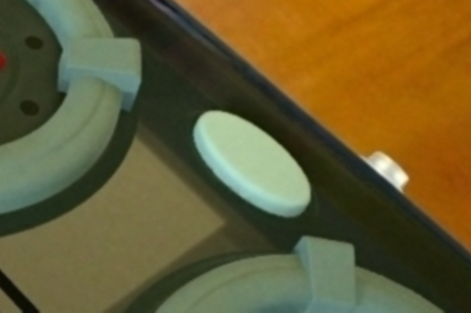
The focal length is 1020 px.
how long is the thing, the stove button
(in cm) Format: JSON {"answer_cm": 2.9}
